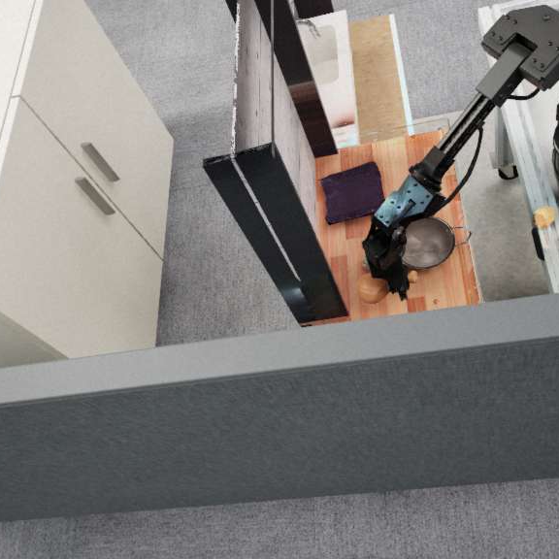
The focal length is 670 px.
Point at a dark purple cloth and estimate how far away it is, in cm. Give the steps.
Location: (365, 180)
Edges: (326, 199), (382, 185)
Span in pixels = √((382 − 326)² + (199 − 185)²) = 58 px
Real span ≈ 10.2 cm
Distance = focal length × real span / span in pixels = 670 × 10.2 / 58 = 117.8 cm
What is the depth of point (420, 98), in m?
2.00
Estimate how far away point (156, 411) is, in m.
0.97
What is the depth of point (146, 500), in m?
1.51
